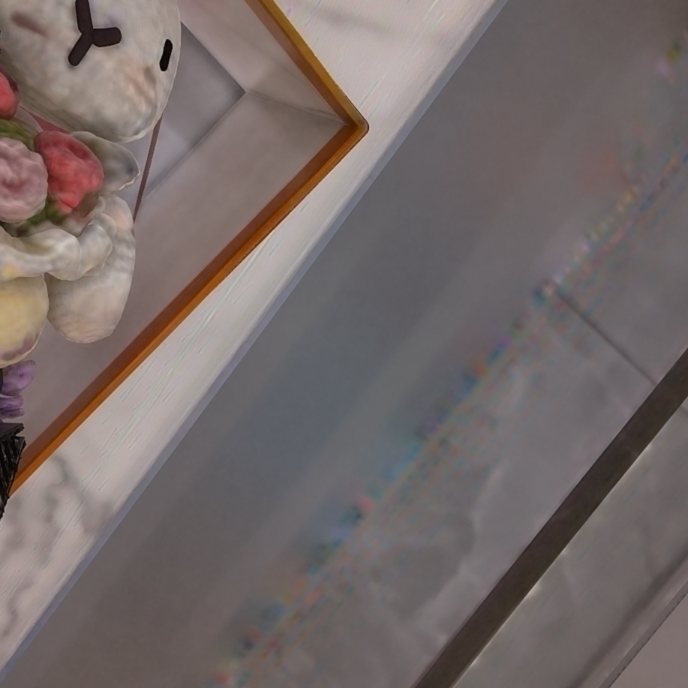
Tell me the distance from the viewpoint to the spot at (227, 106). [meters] It's 0.319 m away.
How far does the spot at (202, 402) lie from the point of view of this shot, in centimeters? Maybe 36.2 cm.
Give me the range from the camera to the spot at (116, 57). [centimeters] The depth is 18.6 cm.
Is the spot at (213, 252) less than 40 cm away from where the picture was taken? yes
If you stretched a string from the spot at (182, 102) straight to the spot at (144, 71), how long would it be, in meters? Around 0.123 m, point to point.
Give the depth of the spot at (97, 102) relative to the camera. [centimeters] Roughly 18.9 cm from the viewpoint.
